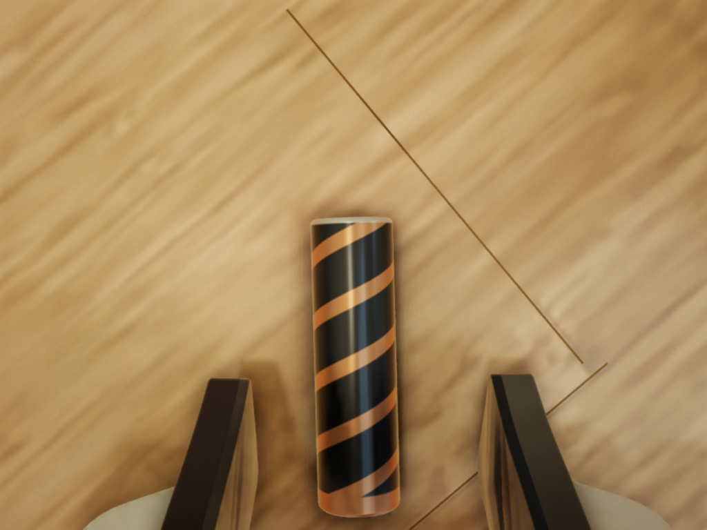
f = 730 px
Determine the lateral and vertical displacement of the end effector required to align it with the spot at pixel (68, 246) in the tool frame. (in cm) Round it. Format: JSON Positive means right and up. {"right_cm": -6, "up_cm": 2}
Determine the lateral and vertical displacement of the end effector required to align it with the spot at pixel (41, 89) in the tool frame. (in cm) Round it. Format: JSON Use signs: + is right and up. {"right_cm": -6, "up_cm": 5}
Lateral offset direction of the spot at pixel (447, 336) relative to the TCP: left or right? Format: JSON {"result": "right"}
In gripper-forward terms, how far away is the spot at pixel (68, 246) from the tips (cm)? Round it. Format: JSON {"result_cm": 2}
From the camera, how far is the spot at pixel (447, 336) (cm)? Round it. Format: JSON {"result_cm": 13}
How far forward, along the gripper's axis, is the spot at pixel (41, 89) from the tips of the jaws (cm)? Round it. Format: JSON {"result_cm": 3}
